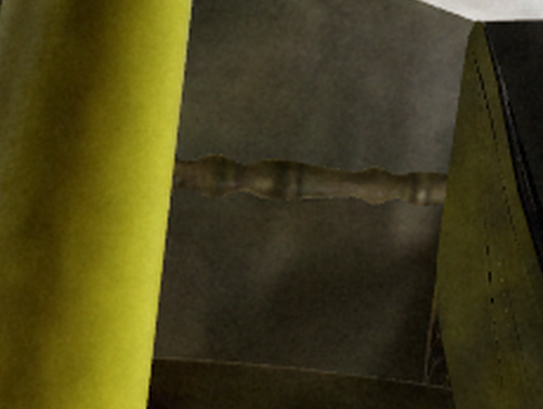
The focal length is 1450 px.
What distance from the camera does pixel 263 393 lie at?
2.169 feet

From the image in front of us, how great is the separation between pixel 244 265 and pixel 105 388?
870mm

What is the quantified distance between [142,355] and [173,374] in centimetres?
28.4

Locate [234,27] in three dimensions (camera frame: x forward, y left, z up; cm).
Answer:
(101.3, 2.5, 12.4)

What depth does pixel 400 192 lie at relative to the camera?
0.757 metres

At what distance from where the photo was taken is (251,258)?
4.015ft

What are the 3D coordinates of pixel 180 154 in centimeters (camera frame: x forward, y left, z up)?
(112.1, 7.0, 3.8)

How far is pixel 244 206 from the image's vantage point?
117.0 centimetres

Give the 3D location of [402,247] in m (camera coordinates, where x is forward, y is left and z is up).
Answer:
(1.206, -0.107, -0.034)

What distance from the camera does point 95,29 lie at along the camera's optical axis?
0.430 meters

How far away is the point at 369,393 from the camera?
26.25 inches

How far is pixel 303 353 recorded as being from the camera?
1333 millimetres

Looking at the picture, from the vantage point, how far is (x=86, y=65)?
42.1 cm

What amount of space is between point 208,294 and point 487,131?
1.193 metres

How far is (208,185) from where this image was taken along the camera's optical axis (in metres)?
0.753
